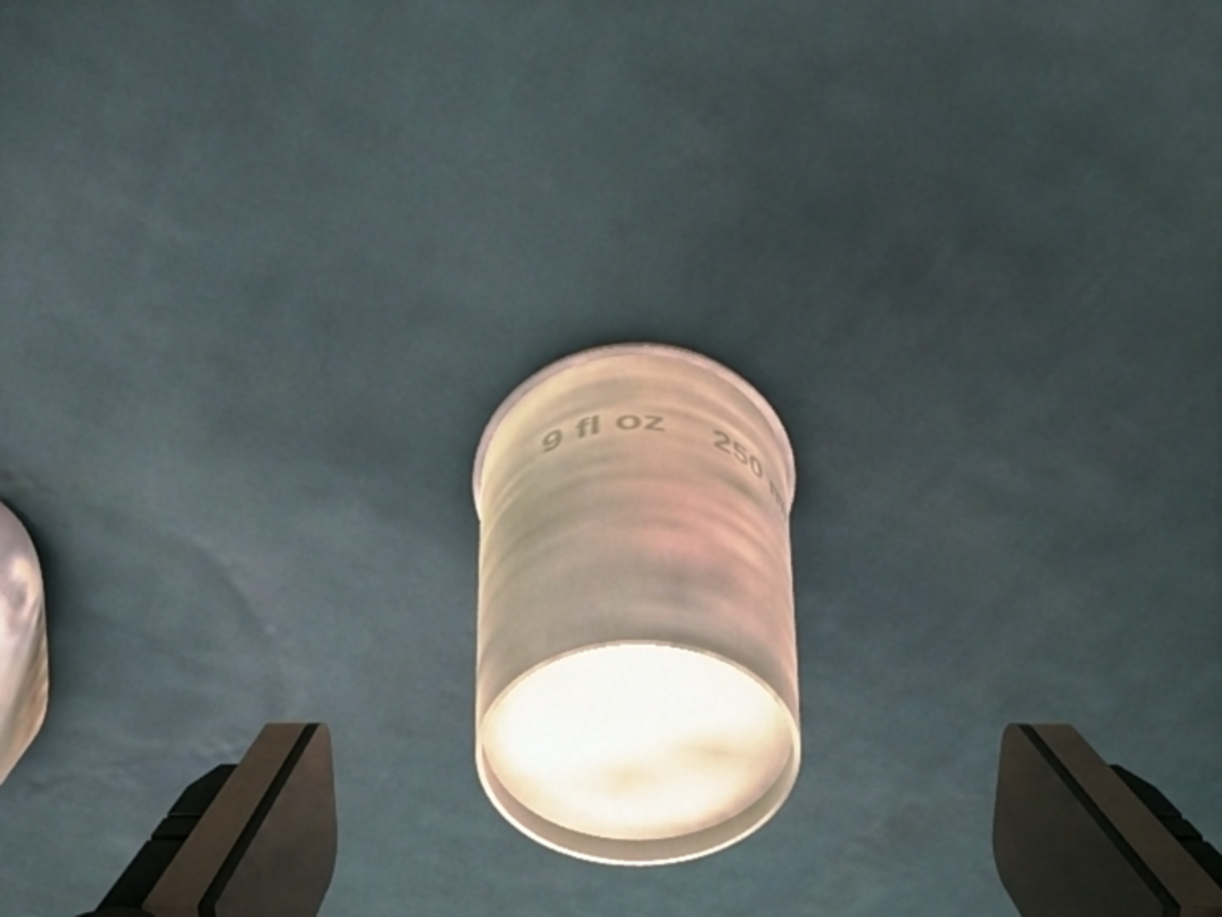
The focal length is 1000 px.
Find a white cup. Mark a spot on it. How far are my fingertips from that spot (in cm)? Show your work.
Where the fingertips would meet: at (663, 763), depth ≈ 13.5 cm
White cup: at (638, 526), depth ≈ 17.1 cm
Forward = object depth − fingertip depth = 17.1 − 13.5 = 3.6 cm
Right of the fingertips ≈ -0.2 cm
Down from the fingertips ≈ -2.9 cm
Distance = √(forward² + right² + down²) = √(3.6² + (-0.2)² + (-2.9)²) = 4.6 cm
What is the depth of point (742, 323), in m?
0.212
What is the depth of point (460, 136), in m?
0.192
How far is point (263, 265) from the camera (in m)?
0.206
